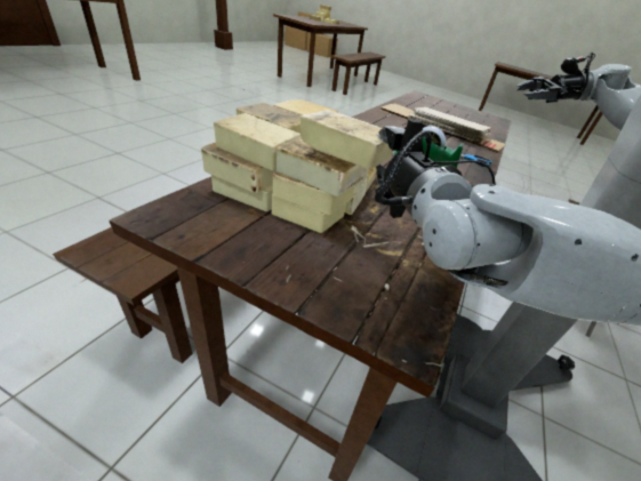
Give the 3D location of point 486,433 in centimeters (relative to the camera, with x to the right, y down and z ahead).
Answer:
(56.3, 65.4, 99.0)

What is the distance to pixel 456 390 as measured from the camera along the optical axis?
1037 mm

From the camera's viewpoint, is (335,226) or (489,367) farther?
(489,367)

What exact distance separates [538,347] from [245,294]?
2.592ft

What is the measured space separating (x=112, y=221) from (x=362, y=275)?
1.460 feet

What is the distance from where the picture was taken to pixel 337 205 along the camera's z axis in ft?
2.01

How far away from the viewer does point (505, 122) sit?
63.20 inches

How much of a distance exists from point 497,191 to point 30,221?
2089 millimetres

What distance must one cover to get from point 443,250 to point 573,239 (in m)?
0.11

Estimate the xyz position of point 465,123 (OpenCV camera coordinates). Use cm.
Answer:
(60.0, -48.0, 122.2)

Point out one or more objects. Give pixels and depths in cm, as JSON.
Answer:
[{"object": "pale block", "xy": [247, 134], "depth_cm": 61.2}, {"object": "cream foam block", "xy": [345, 143], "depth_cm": 51.0}]

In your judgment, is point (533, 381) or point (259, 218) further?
point (533, 381)

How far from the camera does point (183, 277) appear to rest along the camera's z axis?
74.2cm

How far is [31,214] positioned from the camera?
1.76 meters

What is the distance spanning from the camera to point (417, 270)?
583 mm

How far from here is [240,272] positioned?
537 millimetres

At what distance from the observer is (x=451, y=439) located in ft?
3.23

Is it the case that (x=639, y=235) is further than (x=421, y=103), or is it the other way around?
(x=421, y=103)
